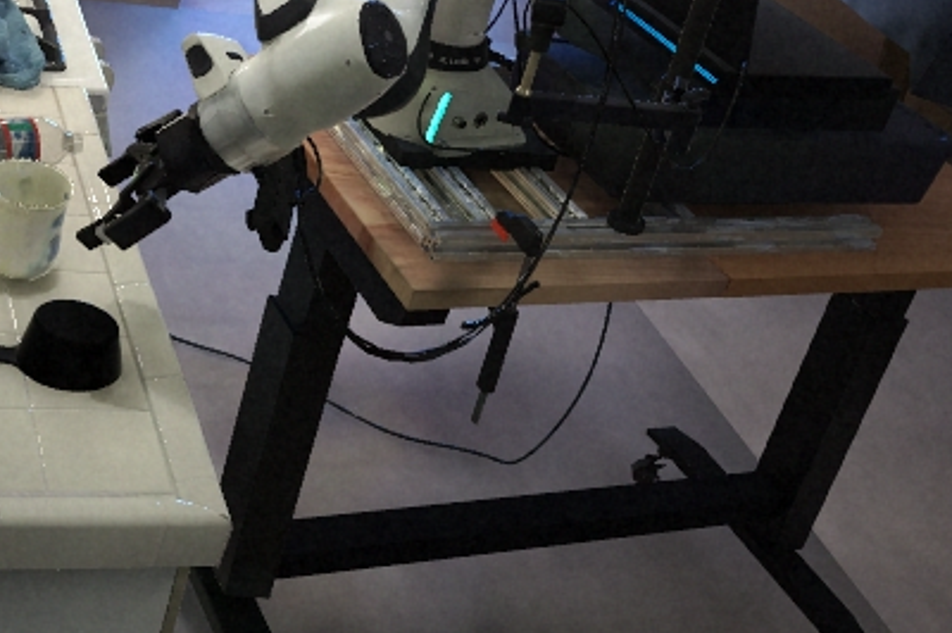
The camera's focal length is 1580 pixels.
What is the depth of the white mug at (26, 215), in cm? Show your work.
Actual size ≈ 12.5 cm
Edge pixels: (22, 283), (31, 159)
Apparent size = √((31 − 22)² + (283 − 159)²) = 124 px
Distance from the camera = focal length × actual size / apparent size = 1580 × 12.5 / 124 = 159.3 cm
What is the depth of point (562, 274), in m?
1.93
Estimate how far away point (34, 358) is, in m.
1.43
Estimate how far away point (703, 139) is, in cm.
200.6
